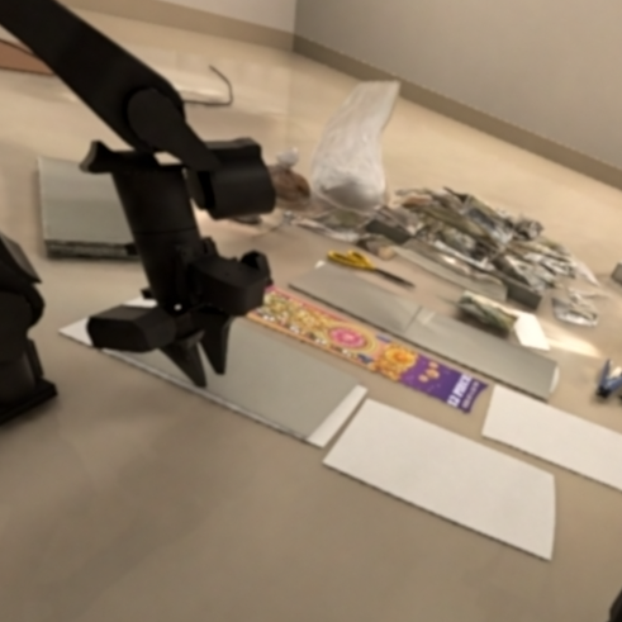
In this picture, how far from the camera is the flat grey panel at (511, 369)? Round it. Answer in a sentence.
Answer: Seen from the camera, the flat grey panel at (511, 369) lies at a depth of 0.69 meters.
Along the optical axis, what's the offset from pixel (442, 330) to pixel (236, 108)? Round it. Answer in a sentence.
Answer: The offset in depth of pixel (236, 108) relative to pixel (442, 330) is 1.09 meters.
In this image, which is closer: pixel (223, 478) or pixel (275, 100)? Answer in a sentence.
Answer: Weighing pixel (223, 478) against pixel (275, 100) for camera distance, the nearer is pixel (223, 478).
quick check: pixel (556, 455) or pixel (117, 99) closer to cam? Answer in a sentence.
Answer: When pixel (556, 455) and pixel (117, 99) are compared by distance to the camera, the closer is pixel (117, 99).
